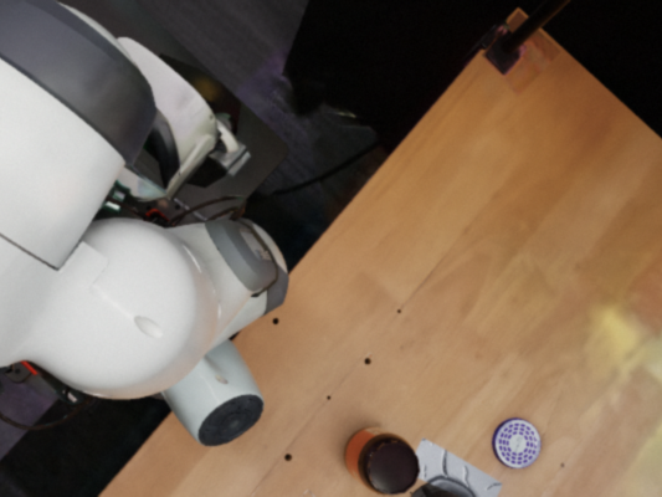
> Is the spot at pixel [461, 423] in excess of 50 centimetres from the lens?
Yes.
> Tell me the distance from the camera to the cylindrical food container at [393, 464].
About 96.4 centimetres.
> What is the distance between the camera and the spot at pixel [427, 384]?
About 110.8 centimetres.
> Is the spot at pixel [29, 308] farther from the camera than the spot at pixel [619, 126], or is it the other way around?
The spot at pixel [619, 126].
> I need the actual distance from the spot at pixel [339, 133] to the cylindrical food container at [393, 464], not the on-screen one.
About 118.0 centimetres.
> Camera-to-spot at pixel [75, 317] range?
About 42.1 centimetres.
